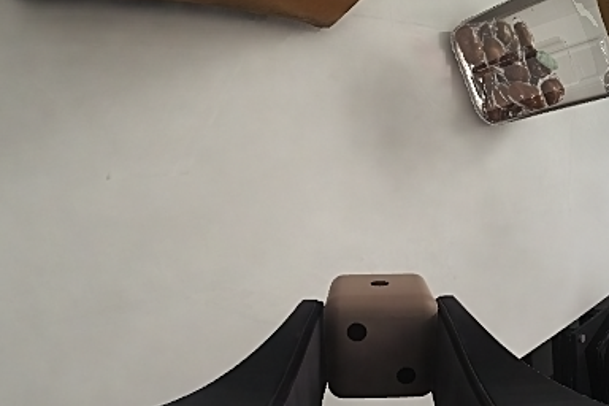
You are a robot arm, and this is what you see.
Operator: Give me the width of the die, please. Answer in inches.
Robot: 1.1 in
Operator: Which one is less deep in the scene, the die or the lidded jar at (517, 49)?
Robot: The die
